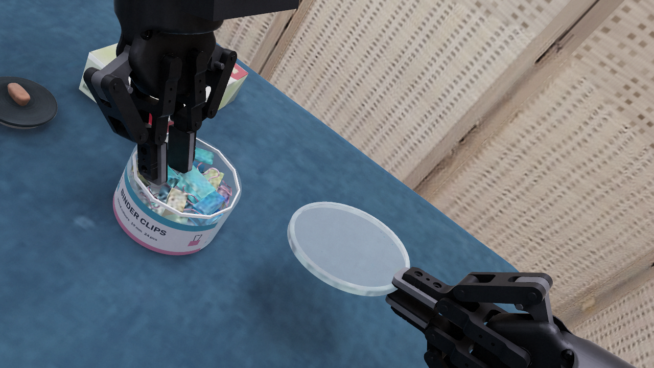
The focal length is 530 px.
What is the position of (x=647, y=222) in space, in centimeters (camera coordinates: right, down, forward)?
(60.1, 7.2, 99.2)

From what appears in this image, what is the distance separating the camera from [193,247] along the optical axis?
463 millimetres

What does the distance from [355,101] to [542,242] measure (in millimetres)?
465

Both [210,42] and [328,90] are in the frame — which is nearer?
[210,42]

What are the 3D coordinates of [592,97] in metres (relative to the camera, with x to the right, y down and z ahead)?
(0.426, -0.138, 0.847)

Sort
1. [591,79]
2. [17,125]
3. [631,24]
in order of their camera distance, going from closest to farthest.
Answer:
[17,125] < [631,24] < [591,79]

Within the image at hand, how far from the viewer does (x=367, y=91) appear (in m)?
1.044

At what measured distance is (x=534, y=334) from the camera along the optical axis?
0.336 metres

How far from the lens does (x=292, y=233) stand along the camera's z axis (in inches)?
15.79

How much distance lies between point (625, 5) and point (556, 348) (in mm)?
618

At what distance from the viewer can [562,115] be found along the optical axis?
0.871 meters

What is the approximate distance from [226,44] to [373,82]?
424 mm

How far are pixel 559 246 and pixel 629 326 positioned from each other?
0.620 ft

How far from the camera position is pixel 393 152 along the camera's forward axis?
40.31 inches

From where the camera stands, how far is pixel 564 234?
1034 millimetres

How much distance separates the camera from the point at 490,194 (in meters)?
0.993

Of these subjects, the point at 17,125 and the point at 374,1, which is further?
the point at 374,1
